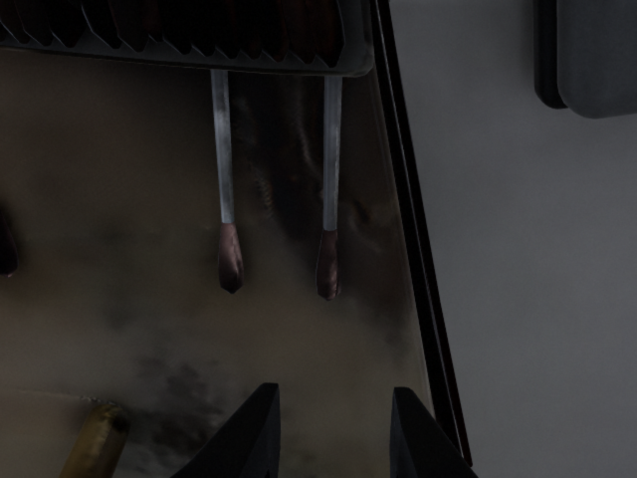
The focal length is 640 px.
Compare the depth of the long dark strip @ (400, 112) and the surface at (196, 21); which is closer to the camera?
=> the surface at (196, 21)
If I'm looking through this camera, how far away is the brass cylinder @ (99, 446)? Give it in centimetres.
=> 16.7 centimetres
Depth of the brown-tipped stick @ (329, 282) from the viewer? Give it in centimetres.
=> 15.4 centimetres
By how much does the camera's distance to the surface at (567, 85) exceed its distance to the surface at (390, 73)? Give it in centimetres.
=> 50.9 centimetres
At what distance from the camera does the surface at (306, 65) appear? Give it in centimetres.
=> 11.1 centimetres
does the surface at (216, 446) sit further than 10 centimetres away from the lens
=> no
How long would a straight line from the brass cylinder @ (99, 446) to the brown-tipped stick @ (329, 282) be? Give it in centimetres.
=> 7.5 centimetres
